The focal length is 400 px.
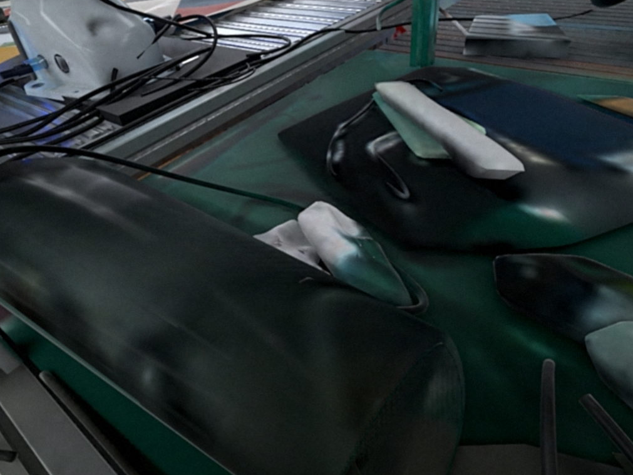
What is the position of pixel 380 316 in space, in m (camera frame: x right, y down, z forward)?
(0.030, 0.037, 0.188)

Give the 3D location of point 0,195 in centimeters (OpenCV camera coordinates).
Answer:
(-20.8, -2.8, 26.5)

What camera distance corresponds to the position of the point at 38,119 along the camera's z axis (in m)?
0.475

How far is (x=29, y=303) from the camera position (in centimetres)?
20.5

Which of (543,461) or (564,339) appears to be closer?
(543,461)

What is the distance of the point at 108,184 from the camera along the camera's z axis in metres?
0.295

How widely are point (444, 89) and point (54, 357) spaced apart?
20.51 inches

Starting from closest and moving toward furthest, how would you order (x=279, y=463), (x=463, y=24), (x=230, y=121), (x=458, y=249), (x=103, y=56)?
(x=279, y=463) → (x=458, y=249) → (x=103, y=56) → (x=230, y=121) → (x=463, y=24)

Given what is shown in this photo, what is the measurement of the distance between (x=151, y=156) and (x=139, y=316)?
1.099ft

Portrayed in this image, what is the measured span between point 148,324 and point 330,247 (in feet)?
0.490

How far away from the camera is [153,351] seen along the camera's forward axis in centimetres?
16.7

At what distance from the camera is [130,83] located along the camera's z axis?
19.19 inches

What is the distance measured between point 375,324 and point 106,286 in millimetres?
128

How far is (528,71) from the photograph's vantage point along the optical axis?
585mm

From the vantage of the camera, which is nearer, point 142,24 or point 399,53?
point 142,24

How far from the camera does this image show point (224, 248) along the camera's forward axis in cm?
22.6

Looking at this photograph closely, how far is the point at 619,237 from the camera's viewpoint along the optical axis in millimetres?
319
